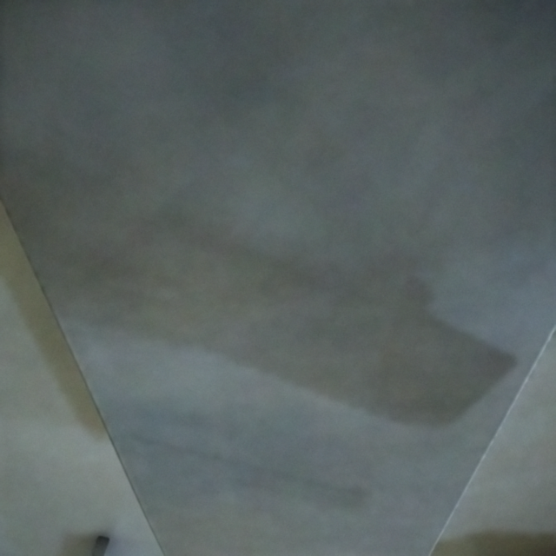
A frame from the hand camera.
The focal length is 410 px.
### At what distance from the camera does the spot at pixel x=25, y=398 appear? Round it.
Looks like 6in.

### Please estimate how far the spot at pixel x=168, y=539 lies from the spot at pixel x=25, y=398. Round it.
~3in

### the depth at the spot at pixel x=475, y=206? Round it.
2in.

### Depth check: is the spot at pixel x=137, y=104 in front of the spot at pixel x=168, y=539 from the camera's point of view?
Yes

